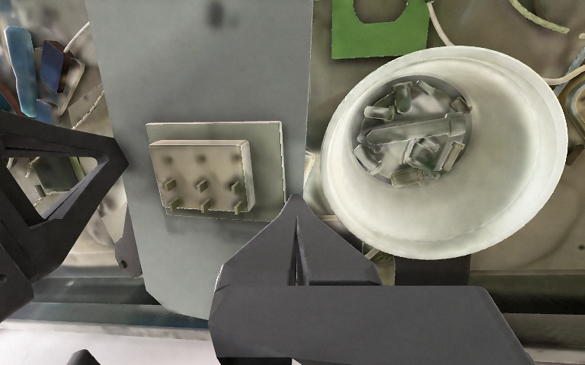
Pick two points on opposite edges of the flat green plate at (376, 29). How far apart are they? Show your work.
Physical size ~ 6.3 cm
Endpoints: (332, 29), (427, 29)
Size in the image = 427 - 332 = 95 px
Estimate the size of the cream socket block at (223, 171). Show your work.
Physical size ~ 6.5 cm
Endpoints: (154, 173), (284, 171)
Size in the image = sqrt((284 - 154)**2 + (173 - 171)**2) = 130 px
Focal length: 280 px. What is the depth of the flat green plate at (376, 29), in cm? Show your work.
Depth = focal length * physical size / size in the image = 280 * 6.3 / 95 = 18.6 cm
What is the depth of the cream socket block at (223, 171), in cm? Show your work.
Depth = focal length * physical size / size in the image = 280 * 6.5 / 130 = 14.0 cm
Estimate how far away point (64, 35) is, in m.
0.252
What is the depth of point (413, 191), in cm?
22.8
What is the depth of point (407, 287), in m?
0.070
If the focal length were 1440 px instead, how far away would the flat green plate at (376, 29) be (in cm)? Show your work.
Depth = focal length * physical size / size in the image = 1440 * 6.3 / 95 = 95.5 cm
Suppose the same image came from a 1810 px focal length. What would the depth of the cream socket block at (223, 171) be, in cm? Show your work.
Depth = focal length * physical size / size in the image = 1810 * 6.5 / 130 = 90.5 cm
